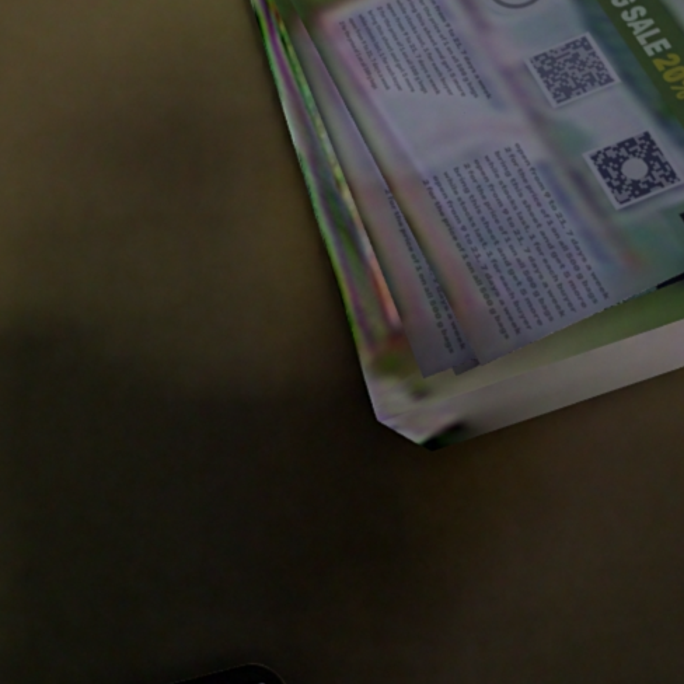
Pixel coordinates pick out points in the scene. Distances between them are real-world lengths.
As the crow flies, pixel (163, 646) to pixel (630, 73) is eight inches.
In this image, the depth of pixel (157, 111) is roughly twelve inches.
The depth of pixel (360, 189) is ten inches.
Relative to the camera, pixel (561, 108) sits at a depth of ten inches.
